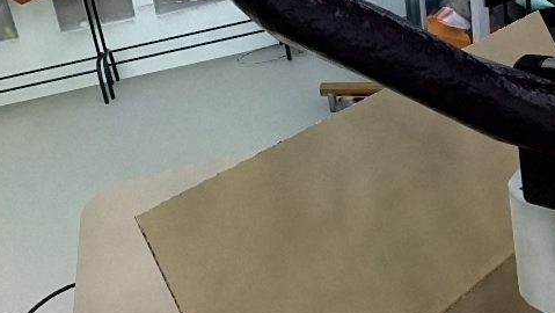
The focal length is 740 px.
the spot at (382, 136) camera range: 17 in
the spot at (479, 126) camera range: 8 in
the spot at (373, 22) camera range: 8 in
